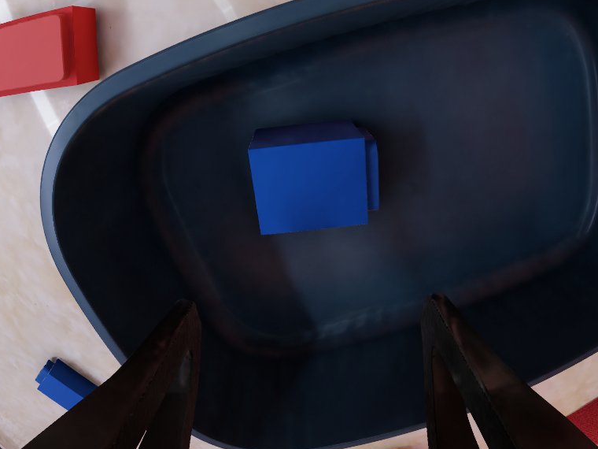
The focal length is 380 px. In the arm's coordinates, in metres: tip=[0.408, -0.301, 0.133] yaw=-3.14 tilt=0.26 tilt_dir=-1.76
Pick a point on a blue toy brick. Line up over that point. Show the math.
Blue toy brick: at (315, 158)
Going straight down, the gripper lands at: (301, 211)
Gap right in the picture: about 0.004 m
Gap up in the picture: about 0.034 m
Picture right, in the arm's axes = (cos(yaw), sin(yaw)) = (cos(-3.14), sin(-3.14)) = (-1.000, -0.002)
Picture up, in the arm's axes = (-sin(yaw), cos(yaw)) = (0.002, -1.000)
Move = gap right * picture right + gap up * picture up = 0.004 * (-1.000, -0.002) + 0.034 * (0.002, -1.000) = (-0.004, -0.034) m
New position = tip + move = (0.408, -0.301) + (-0.004, -0.034) = (0.404, -0.335) m
Length of the move = sqrt((-0.004)^2 + (-0.034)^2) = 0.034 m
Lined up already (within 0.02 m)? 0.034 >= 0.02, so no
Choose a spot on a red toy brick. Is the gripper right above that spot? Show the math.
Red toy brick: at (43, 53)
Going straight down, the gripper lands at: (301, 211)
Gap right in the picture: about -0.099 m
Gap up in the picture: about 0.077 m
Picture right, in the arm's axes = (cos(yaw), sin(yaw)) = (cos(-3.14), sin(-3.14)) = (-1.000, -0.002)
Picture up, in the arm's axes = (-sin(yaw), cos(yaw)) = (0.002, -1.000)
Move = gap right * picture right + gap up * picture up = -0.099 * (-1.000, -0.002) + 0.077 * (0.002, -1.000) = (0.099, -0.077) m
New position = tip + move = (0.408, -0.301) + (0.099, -0.077) = (0.507, -0.378) m
Length of the move = sqrt(0.099^2 + (-0.077)^2) = 0.125 m
Lined up (within 0.02 m)? 0.125 >= 0.02, so no
